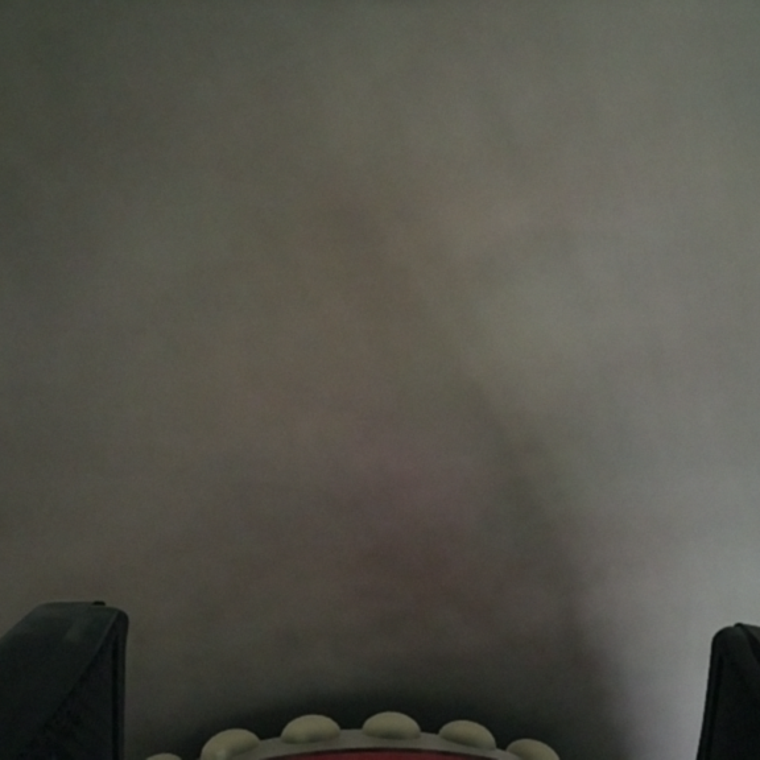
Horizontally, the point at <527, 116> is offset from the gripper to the right.
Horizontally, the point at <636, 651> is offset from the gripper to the right.
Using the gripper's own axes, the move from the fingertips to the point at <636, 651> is 1.4 inches right, 1.3 inches down and 2.4 inches forward.
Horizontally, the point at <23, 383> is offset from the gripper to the left.
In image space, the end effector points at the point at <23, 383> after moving up.
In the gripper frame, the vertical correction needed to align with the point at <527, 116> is 2.1 inches up.
